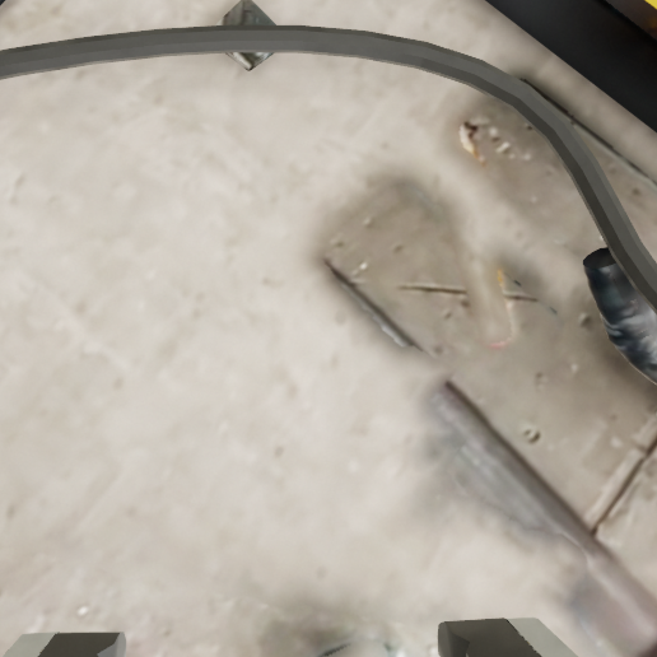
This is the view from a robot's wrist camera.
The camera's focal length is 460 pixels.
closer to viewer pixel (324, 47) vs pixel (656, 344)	pixel (324, 47)
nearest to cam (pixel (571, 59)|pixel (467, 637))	pixel (467, 637)
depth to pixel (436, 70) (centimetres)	14
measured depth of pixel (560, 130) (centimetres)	14
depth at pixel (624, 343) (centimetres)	16
